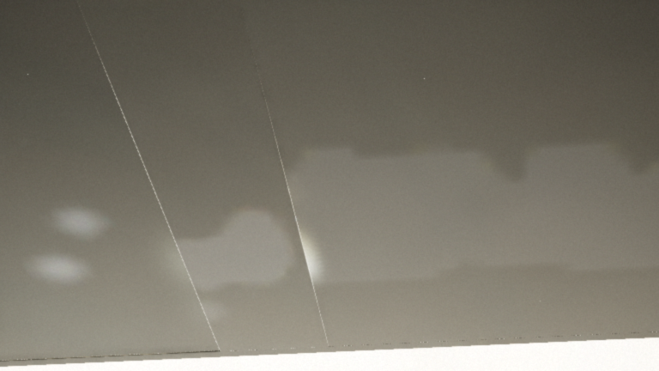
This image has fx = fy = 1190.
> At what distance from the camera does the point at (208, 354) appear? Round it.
4.8 metres.
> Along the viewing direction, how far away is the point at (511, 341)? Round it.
4.7 metres.
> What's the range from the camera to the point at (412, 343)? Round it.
4.7 metres.
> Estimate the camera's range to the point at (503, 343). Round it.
4.7 metres.
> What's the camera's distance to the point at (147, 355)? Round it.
4.9 metres.
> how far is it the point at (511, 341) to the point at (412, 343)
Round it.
0.4 metres.
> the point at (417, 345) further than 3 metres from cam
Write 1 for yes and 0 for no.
1
